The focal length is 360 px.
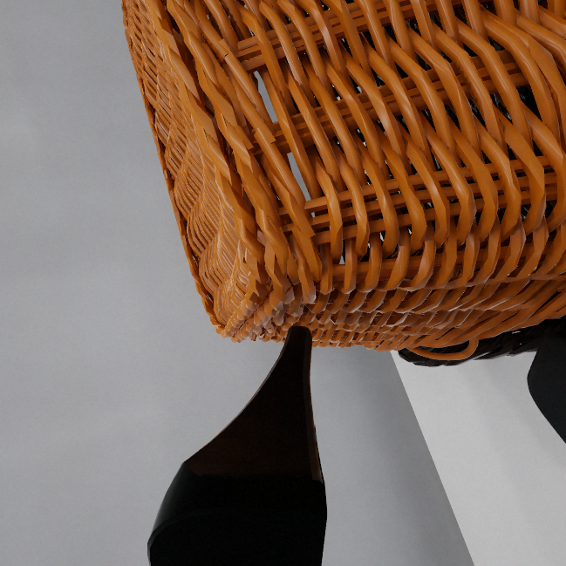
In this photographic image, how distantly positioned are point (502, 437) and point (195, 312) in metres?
0.278

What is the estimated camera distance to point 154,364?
336 mm

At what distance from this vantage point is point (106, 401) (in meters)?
0.317

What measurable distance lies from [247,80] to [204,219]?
91 millimetres

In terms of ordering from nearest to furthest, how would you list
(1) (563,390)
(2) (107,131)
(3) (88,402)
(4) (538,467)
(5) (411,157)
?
(5) (411,157) < (1) (563,390) < (4) (538,467) < (3) (88,402) < (2) (107,131)

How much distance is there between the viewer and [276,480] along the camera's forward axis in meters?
0.049

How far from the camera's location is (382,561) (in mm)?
335

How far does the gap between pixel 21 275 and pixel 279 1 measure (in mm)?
344

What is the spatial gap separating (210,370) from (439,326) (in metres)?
0.259

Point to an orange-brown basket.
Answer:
[212,139]

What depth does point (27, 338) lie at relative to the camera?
0.316 metres

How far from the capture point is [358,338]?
0.168m

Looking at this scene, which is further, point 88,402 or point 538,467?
point 88,402

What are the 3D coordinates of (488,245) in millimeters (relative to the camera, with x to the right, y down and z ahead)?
(47, -9, 82)

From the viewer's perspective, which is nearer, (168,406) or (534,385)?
(534,385)

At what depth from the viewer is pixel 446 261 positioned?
83mm

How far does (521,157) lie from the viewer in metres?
0.074

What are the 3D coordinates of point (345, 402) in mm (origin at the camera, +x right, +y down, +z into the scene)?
(64, 121, 373)
